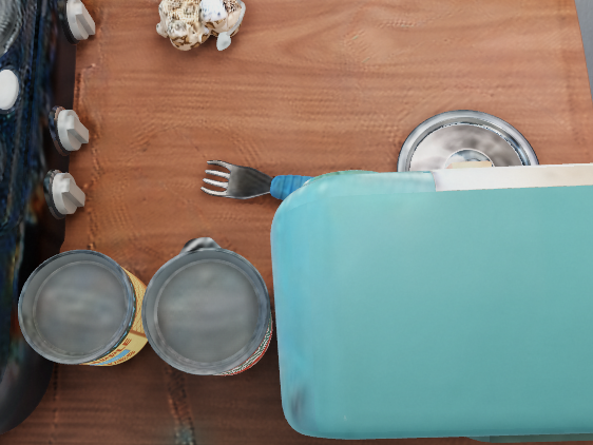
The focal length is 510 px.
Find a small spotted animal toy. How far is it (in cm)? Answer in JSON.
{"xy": [226, 17], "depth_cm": 36.8}
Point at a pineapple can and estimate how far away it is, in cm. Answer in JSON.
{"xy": [81, 317], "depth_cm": 29.6}
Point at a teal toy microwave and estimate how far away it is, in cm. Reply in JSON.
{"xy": [530, 288], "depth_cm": 18.3}
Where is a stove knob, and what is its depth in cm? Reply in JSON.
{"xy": [63, 201], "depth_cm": 33.9}
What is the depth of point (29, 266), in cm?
31.7
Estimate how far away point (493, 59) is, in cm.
38.0
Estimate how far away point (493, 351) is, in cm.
17.8
